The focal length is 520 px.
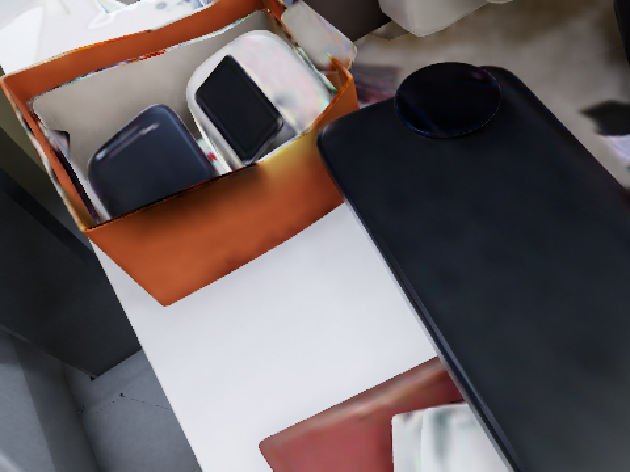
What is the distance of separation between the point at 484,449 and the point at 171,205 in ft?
0.344

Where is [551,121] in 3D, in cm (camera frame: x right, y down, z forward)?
(6.9, -3.4, 14.8)

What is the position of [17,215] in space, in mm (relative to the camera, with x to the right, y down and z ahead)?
(-259, -18, 473)

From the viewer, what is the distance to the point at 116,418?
26.81 inches

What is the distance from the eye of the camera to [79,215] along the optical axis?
0.484 ft

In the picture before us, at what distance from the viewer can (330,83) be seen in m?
0.183

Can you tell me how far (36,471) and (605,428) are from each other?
0.582 m

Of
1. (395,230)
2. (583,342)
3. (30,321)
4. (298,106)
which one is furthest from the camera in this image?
(30,321)

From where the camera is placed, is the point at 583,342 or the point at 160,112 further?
the point at 160,112

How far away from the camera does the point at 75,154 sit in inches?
7.70

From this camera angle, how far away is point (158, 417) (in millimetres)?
673

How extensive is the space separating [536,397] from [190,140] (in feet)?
0.434

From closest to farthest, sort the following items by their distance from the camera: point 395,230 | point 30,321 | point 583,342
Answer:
1. point 583,342
2. point 395,230
3. point 30,321

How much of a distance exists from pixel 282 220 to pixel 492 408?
95mm

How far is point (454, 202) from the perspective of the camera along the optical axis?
141mm

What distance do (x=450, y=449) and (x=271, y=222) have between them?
9.2 centimetres

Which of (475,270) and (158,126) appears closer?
(475,270)

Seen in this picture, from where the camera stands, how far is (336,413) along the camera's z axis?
153 mm

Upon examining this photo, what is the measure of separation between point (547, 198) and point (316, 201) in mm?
79

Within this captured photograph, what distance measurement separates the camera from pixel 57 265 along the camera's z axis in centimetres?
53.9

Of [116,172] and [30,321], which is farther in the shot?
[30,321]

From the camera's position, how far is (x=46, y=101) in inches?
7.04

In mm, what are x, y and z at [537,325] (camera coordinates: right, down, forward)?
(53, 22, 123)
